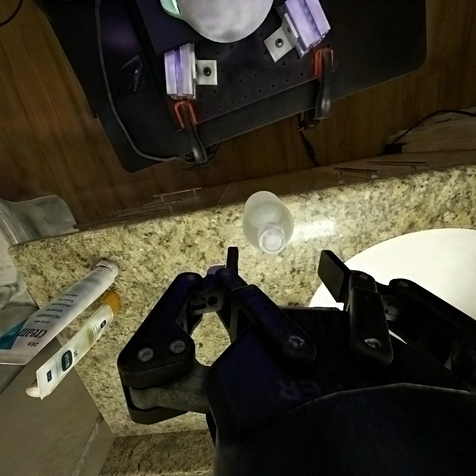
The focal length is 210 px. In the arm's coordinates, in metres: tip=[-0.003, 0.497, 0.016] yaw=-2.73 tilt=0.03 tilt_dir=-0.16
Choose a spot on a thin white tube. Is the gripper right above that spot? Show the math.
Thin white tube: pixel (73, 355)
Where the gripper would land: (272, 243)
Error right in the image ~ -0.271 m
Error up in the image ~ -0.209 m
Image right, in the arm's axes = (cos(yaw), sin(yaw)) = (cos(-2.73), sin(-2.73)) = (-0.916, -0.400)
Image up, in the arm's axes = (-sin(yaw), cos(yaw)) = (0.400, -0.916)
Move = error right * image right + error up * image up = -0.271 * (-0.916, -0.400) + (-0.209) * (0.400, -0.916) = (0.165, 0.300) m
Goal = tip + move = (-0.003, 0.497) + (0.165, 0.300) = (0.162, 0.797) m
Distance to move = sqrt(0.165**2 + 0.300**2) = 0.342 m
Lined up (within 0.02 m)? 0.342 >= 0.02, so no
